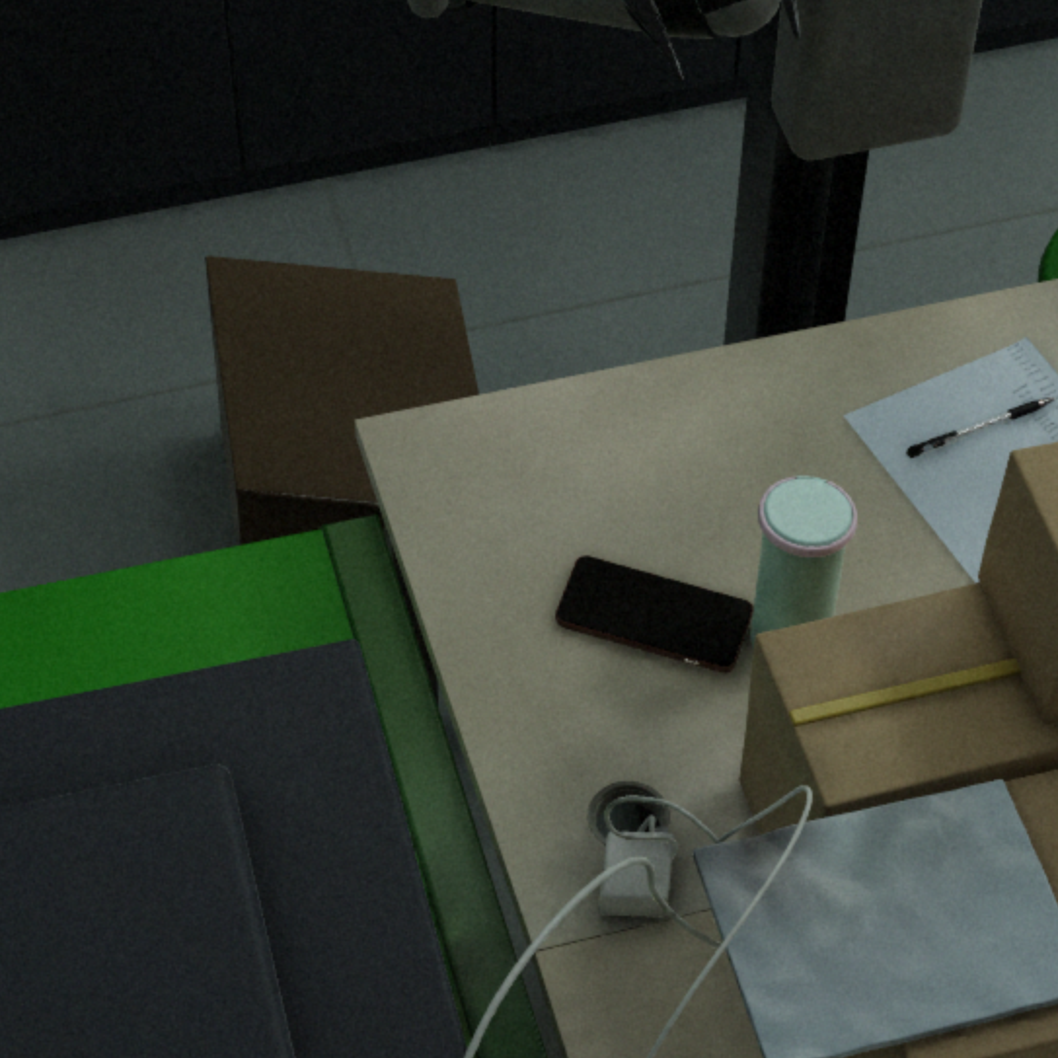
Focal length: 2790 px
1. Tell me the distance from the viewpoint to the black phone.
The range from the camera to the black phone is 2.50 m.
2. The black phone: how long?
The maximum extent of the black phone is roughly 0.17 m.
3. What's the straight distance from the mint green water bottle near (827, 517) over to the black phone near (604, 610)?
Taking depth into account, the mint green water bottle near (827, 517) and the black phone near (604, 610) are 0.26 m apart.
